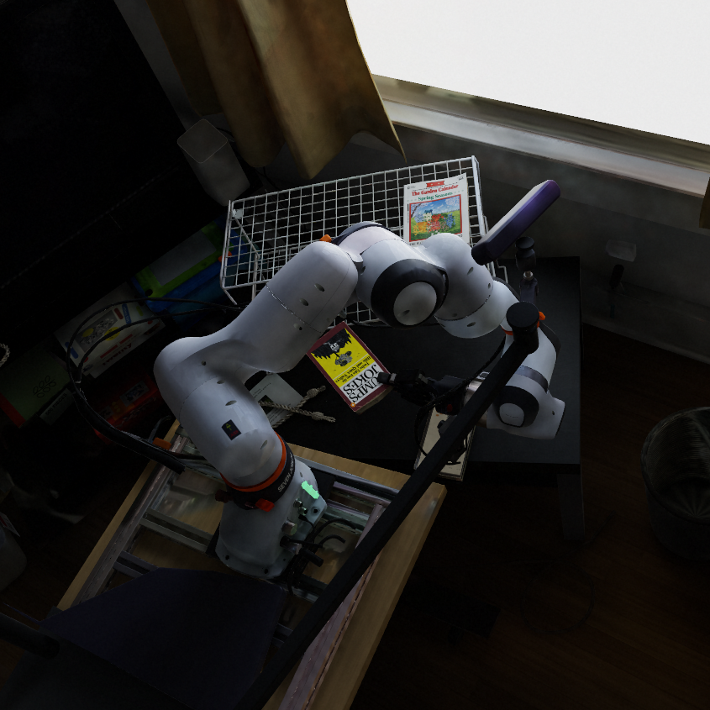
From the viewpoint of this photo, the spot at pixel 111,83 is 6.8 ft away.
From the viewpoint of this photo, the white wire shelf @ 476,173 is 5.9 ft away.
From the viewpoint of this photo, the spot at pixel 148,391 is 8.3 ft away.
From the viewpoint of this photo, the spot at pixel 82,663 is 5.0 ft away.
From the viewpoint of this photo, the spot at pixel 465,184 is 5.7 ft away.
